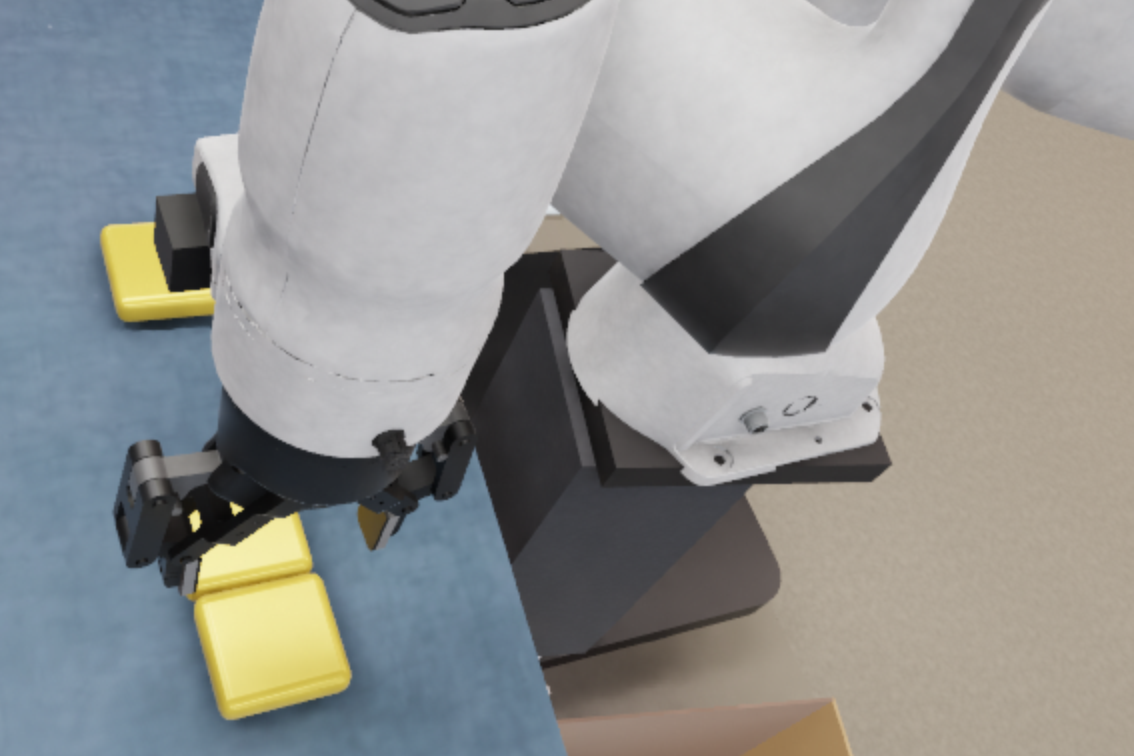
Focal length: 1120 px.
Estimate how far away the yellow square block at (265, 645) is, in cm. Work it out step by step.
Physical size ≈ 6.7 cm
Edge pixels: (206, 661), (337, 627)
Apparent size = √((337 − 206)² + (661 − 627)²) = 135 px
Depth = focal length × physical size ÷ apparent size = 1120 × 6.7 ÷ 135 = 55.6 cm
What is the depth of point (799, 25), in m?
0.314
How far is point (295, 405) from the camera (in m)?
0.345
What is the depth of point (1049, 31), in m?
0.444
